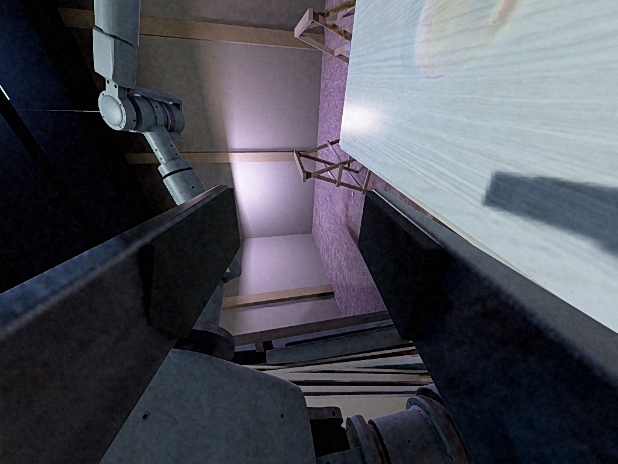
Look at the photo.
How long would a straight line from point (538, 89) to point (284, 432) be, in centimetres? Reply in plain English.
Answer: Looks like 46.9 cm.
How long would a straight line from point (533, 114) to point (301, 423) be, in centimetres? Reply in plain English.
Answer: Looks like 45.9 cm.
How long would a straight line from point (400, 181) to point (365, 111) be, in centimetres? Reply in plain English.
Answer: Looks like 19.0 cm.
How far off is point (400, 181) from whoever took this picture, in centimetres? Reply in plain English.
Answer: About 31.8 cm.
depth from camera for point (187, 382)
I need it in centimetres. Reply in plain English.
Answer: 27.0 cm.
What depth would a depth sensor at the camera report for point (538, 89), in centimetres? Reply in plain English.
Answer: I'd estimate 15.2 cm.
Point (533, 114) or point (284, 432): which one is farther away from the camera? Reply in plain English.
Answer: Point (284, 432) is further.
